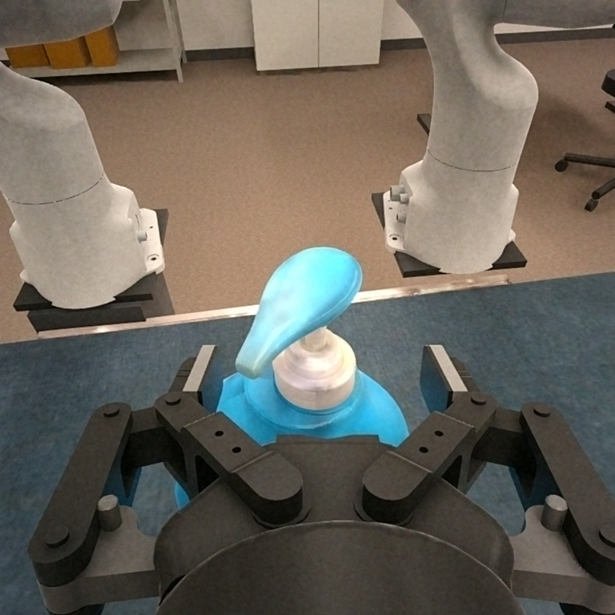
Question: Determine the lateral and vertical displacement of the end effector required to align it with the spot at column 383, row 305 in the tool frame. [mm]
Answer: Shift 89mm right and 128mm down.

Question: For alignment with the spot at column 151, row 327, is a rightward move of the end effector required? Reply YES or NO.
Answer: NO.

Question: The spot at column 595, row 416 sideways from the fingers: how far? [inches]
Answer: Something like 11.1in right.

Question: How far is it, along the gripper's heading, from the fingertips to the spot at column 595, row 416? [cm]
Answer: The spot at column 595, row 416 is 20.7cm ahead.

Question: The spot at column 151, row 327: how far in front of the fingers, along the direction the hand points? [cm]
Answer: Still 33.0cm.

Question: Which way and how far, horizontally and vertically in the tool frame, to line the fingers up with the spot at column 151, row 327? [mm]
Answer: It's 194mm left and 144mm down.

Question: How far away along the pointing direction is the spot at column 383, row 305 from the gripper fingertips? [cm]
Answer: The spot at column 383, row 305 is 36.1cm ahead.

